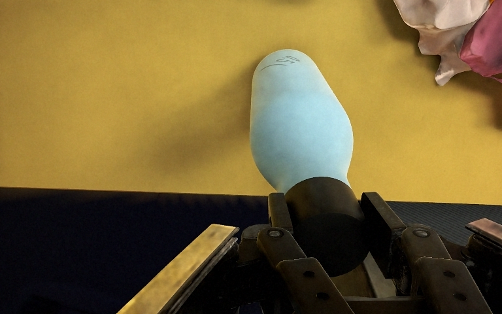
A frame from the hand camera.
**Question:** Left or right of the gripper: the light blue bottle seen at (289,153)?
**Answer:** left

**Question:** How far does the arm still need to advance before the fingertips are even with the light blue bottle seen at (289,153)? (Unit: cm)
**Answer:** 3.1

